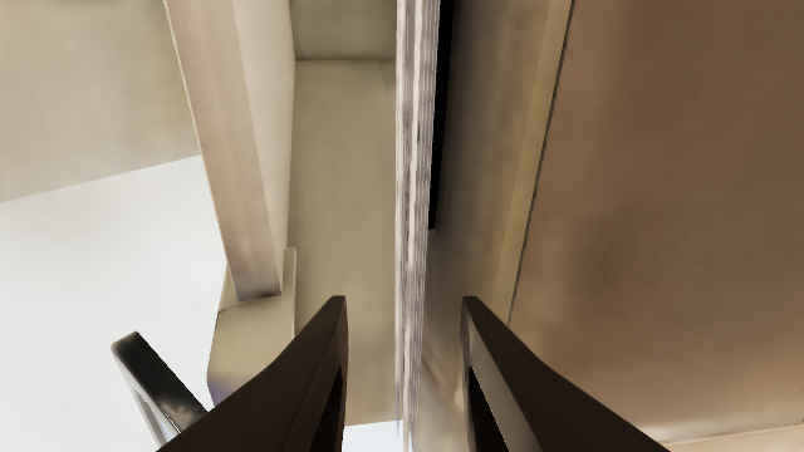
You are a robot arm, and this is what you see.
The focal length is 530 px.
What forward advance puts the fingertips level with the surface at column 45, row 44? 11.3 inches
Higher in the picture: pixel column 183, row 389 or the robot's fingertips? the robot's fingertips
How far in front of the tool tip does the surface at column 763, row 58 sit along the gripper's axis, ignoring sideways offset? 0.9 inches
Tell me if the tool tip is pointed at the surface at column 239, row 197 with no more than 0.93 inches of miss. no
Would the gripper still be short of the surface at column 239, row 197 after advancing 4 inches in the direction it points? no
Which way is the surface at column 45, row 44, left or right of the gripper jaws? left
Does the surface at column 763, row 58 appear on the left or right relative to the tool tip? right
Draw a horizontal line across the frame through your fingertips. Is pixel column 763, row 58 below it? no
